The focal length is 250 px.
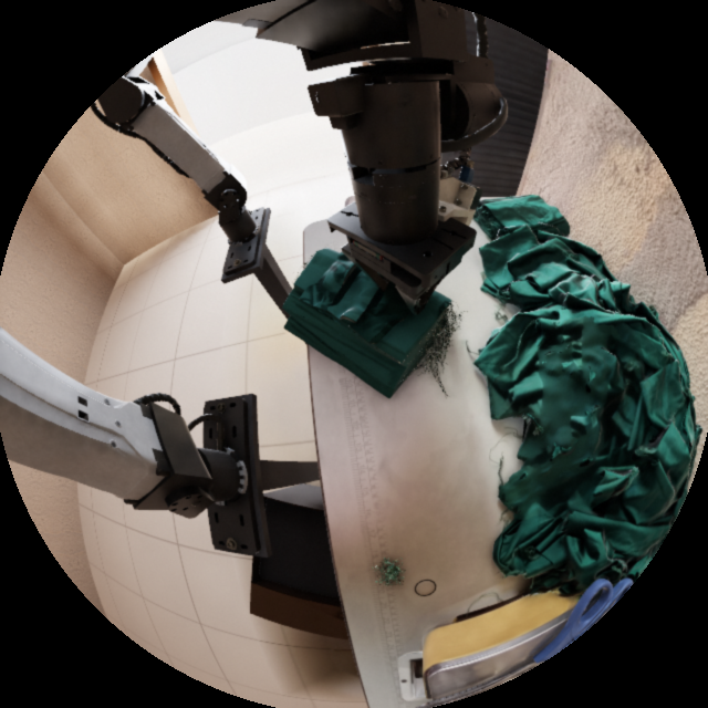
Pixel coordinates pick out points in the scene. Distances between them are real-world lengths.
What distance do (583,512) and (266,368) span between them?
3.783 feet

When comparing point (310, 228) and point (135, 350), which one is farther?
point (135, 350)

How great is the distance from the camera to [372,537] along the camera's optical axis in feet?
0.716

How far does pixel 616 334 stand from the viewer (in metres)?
0.161

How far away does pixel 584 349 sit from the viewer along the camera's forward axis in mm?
183

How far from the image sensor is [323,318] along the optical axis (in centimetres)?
29.6

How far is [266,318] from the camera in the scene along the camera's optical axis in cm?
121.1

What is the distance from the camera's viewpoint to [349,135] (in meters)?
0.093

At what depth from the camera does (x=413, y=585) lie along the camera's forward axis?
7.25 inches

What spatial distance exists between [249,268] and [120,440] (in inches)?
14.62

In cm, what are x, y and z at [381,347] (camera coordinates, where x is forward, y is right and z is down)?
(25.5, 2.8, -0.6)

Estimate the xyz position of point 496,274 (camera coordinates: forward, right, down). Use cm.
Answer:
(31.3, 20.9, -11.6)

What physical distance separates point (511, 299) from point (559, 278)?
0.270ft

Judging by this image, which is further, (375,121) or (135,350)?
(135,350)

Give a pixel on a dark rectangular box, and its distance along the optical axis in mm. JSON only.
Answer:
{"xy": [300, 616], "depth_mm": 381}

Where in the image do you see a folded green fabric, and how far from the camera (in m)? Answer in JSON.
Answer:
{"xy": [409, 334], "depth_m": 0.247}

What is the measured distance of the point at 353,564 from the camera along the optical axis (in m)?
0.206

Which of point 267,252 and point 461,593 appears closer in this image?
point 461,593

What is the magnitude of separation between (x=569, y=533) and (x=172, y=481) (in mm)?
357
